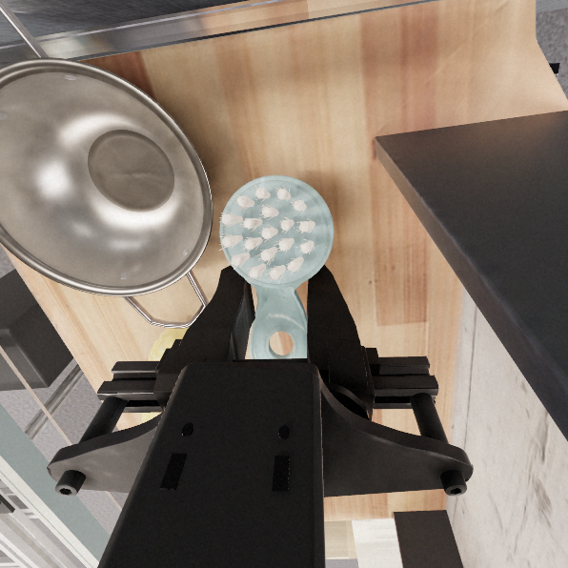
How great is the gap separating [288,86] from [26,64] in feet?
0.297

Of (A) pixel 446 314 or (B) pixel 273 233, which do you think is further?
(A) pixel 446 314

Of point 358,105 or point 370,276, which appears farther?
point 370,276

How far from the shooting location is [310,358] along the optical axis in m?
0.098

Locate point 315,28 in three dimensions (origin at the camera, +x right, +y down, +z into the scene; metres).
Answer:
(0.012, -0.101, 0.095)

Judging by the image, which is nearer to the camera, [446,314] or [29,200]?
[29,200]

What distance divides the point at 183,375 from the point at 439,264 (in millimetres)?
143

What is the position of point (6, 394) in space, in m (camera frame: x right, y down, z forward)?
(-1.054, 0.371, 1.403)

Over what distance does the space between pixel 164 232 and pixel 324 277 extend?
8.5cm

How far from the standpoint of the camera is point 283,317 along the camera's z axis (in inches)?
5.79

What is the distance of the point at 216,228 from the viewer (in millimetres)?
158

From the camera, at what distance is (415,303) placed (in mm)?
178

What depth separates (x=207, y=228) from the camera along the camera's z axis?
12.2 cm

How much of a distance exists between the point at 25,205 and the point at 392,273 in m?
0.181

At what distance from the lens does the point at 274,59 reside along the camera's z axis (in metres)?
0.104

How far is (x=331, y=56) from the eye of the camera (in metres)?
0.101

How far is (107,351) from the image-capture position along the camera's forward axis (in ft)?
0.739
